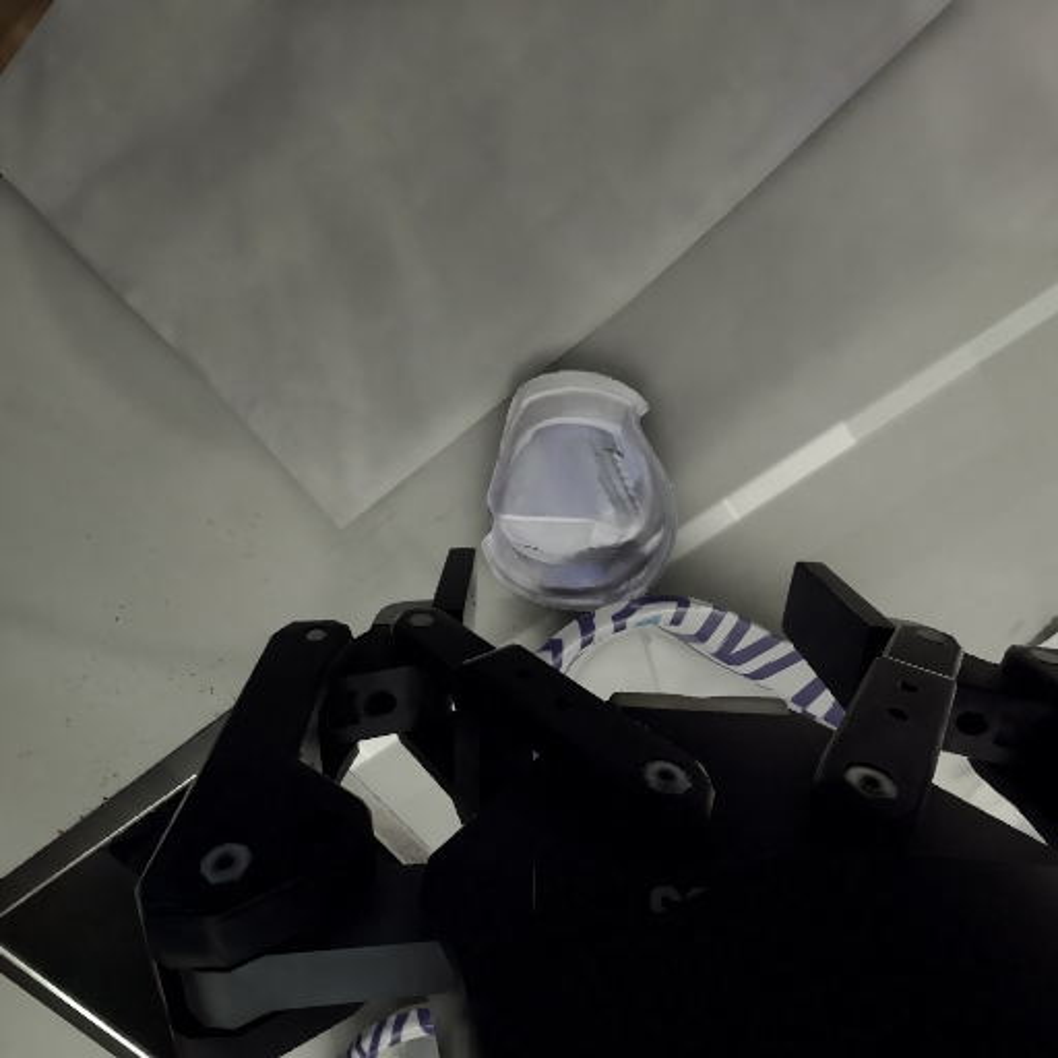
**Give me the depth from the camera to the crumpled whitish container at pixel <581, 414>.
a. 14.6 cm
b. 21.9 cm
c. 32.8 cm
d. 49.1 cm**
b. 21.9 cm

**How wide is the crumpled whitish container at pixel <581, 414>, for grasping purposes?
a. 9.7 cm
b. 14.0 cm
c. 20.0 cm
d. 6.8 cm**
d. 6.8 cm

